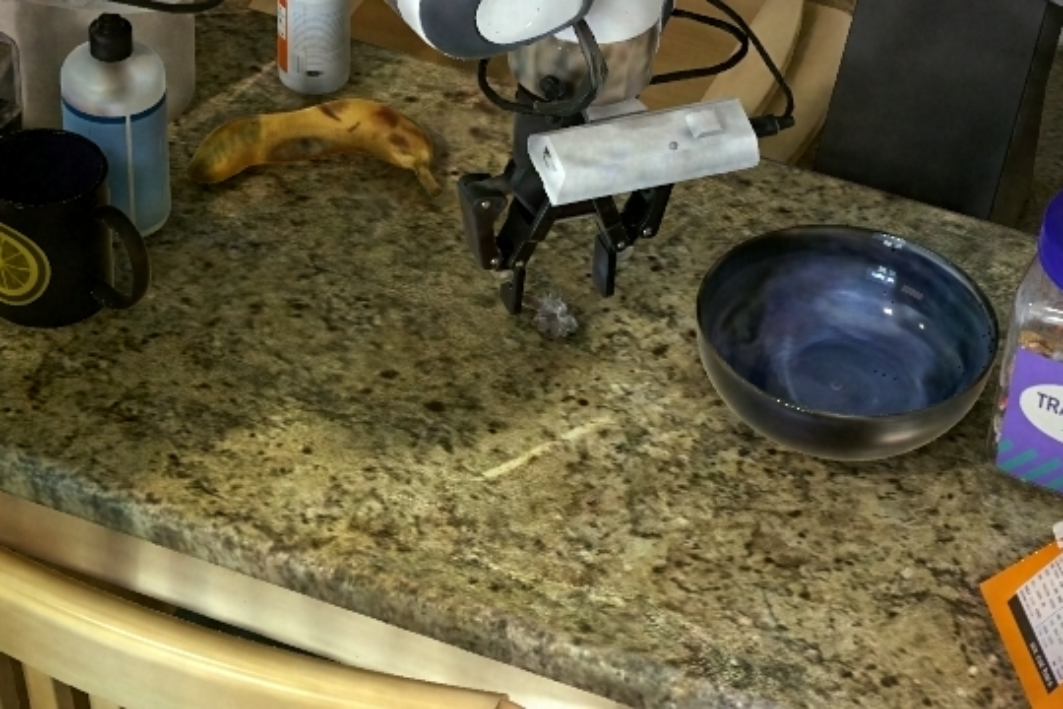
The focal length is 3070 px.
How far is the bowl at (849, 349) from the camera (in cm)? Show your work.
True size ≈ 18.7 cm
Edges: (699, 342), (999, 342)
Size in pixels = 999 − 699 = 300 px
Depth = focal length × true size ÷ size in pixels = 3070 × 18.7 ÷ 300 = 191.4 cm
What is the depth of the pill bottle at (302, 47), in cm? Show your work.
True size ≈ 5.0 cm
Edges: (278, 47), (349, 47)
Size in pixels = 349 − 278 = 71 px
Depth = focal length × true size ÷ size in pixels = 3070 × 5.0 ÷ 71 = 216.2 cm
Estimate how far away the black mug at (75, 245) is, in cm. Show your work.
True size ≈ 11.9 cm
Edges: (75, 133), (75, 322)
Size in pixels = 322 − 133 = 189 px
Depth = focal length × true size ÷ size in pixels = 3070 × 11.9 ÷ 189 = 193.3 cm
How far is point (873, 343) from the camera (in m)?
1.970
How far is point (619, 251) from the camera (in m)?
1.941
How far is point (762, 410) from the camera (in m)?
1.847
